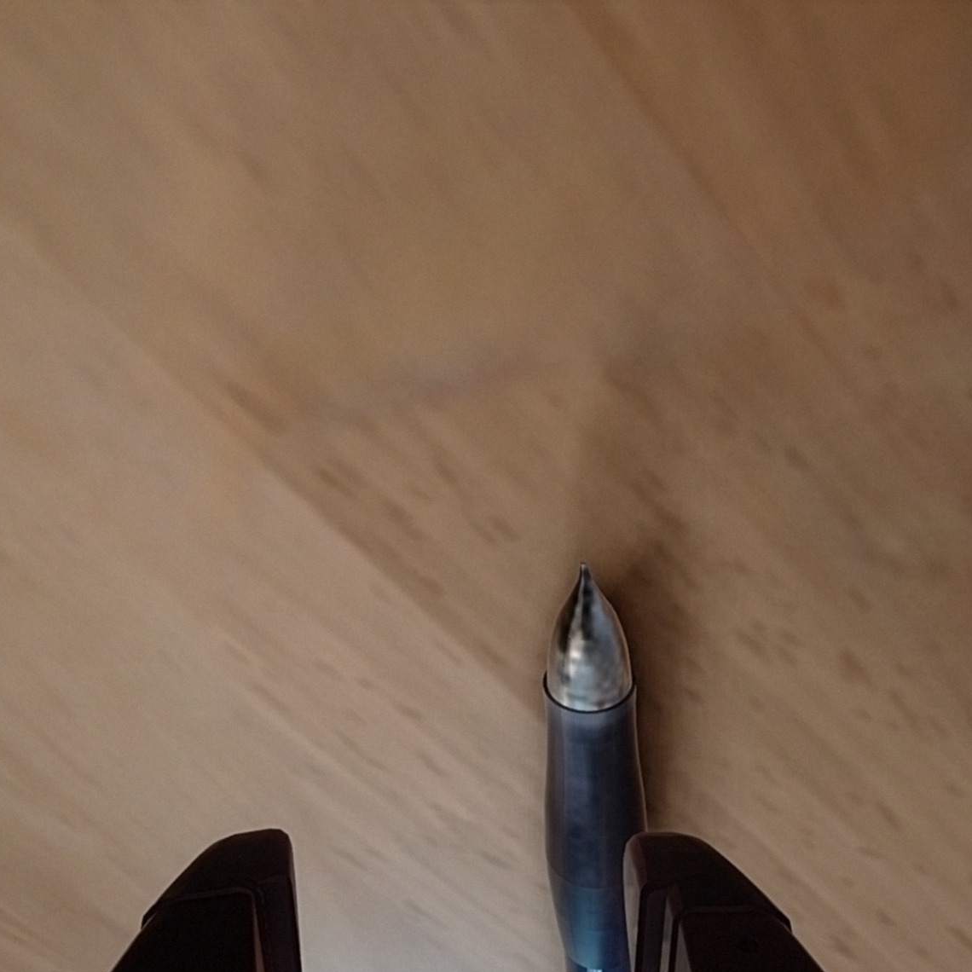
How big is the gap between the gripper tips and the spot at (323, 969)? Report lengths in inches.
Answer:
3 inches
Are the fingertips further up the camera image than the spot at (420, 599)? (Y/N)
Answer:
N
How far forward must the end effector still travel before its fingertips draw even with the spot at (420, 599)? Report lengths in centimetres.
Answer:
4 centimetres
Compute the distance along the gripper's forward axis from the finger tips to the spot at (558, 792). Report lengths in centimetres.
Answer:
3 centimetres
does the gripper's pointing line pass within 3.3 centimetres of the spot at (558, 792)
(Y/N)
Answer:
Y
